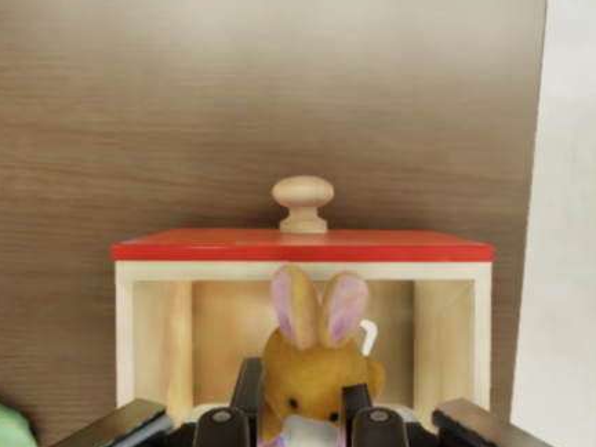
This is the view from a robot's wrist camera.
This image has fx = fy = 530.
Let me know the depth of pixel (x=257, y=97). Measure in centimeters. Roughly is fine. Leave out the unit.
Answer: 24
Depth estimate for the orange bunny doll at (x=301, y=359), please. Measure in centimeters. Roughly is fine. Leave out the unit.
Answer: 15
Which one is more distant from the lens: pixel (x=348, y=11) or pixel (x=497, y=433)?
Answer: pixel (x=348, y=11)
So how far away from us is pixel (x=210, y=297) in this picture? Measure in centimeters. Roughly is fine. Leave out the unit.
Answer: 24
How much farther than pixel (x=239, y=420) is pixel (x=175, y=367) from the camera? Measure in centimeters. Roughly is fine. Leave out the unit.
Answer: 9
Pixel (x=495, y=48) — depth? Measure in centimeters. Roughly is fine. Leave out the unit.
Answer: 23
